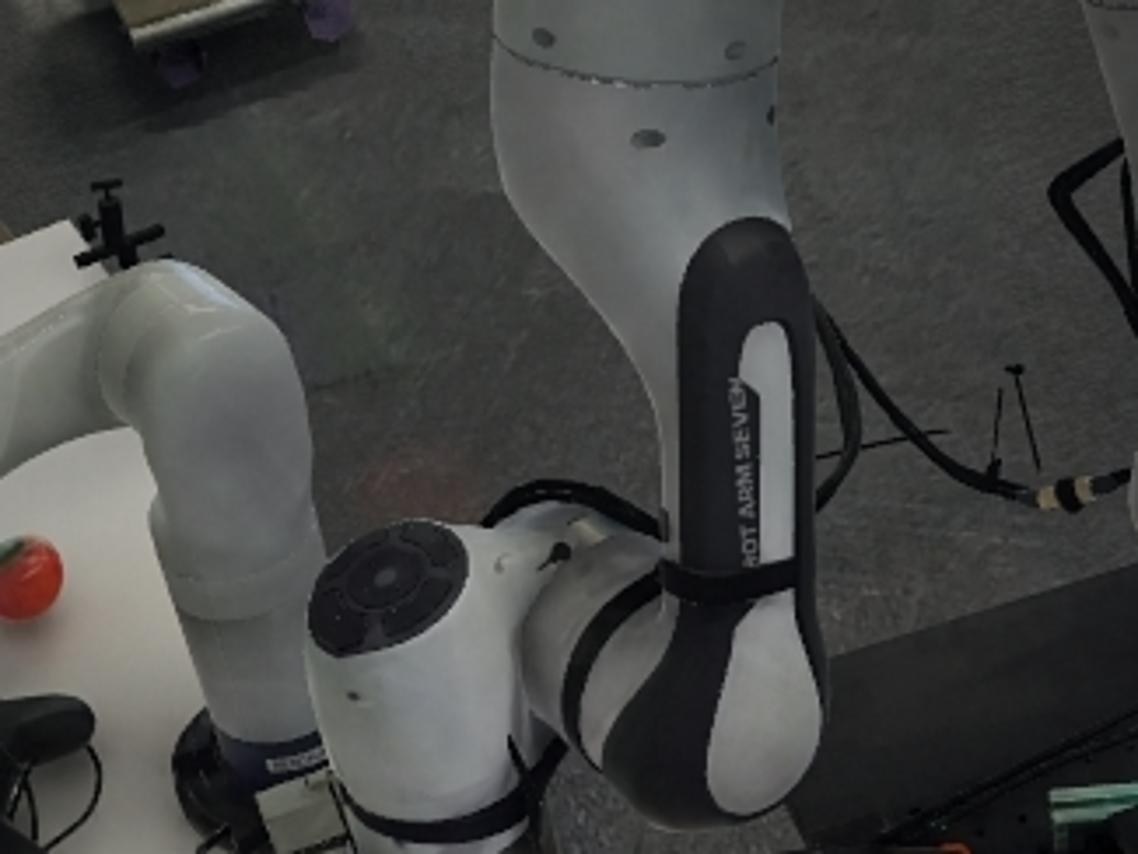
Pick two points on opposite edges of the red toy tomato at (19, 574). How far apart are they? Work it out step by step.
True span: about 5.9 cm
Endpoints: (19, 536), (19, 622)
Apparent span = 622 - 536 = 86 px
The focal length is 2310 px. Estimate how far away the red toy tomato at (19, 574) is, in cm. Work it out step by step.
Distance = focal length * true span / apparent span = 2310 * 5.9 / 86 = 158.5 cm
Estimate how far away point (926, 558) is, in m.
2.59
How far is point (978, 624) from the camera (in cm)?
139.8
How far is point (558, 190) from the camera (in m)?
0.86
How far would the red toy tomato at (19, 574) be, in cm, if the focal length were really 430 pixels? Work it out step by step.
Distance = focal length * true span / apparent span = 430 * 5.9 / 86 = 29.5 cm
